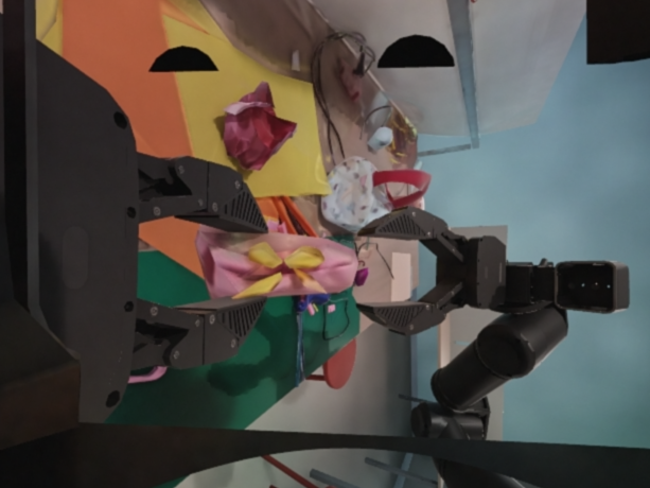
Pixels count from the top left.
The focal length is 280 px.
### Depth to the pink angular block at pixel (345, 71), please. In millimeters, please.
Roughly 723mm.

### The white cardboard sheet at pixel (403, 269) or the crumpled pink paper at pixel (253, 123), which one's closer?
The crumpled pink paper, it seems.

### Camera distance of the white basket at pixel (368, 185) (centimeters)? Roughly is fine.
60cm or so.

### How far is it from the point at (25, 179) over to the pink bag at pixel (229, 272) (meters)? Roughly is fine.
My estimate is 0.18m.

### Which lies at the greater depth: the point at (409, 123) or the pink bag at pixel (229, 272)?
My answer is the point at (409, 123).

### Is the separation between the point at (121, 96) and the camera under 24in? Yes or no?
Yes

